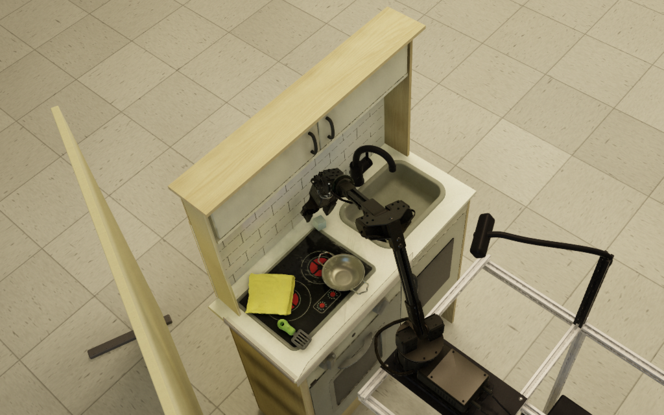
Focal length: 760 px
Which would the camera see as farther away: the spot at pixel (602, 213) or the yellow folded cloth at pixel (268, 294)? The spot at pixel (602, 213)
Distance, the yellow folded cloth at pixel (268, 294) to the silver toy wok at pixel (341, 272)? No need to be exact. Approximately 0.2 metres
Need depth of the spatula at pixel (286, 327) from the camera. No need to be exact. Approximately 1.7 metres
